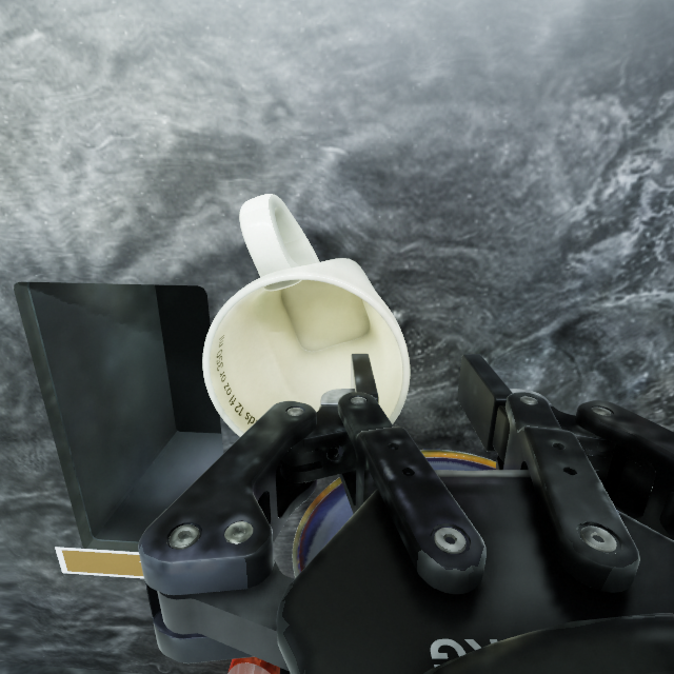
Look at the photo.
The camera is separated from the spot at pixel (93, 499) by 15.5 inches.
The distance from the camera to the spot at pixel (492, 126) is 9.5 inches.
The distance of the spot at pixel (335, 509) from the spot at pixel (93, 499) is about 9.4 inches.
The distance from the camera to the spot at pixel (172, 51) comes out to 9.4 inches.
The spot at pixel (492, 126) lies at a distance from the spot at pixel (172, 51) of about 7.6 inches.
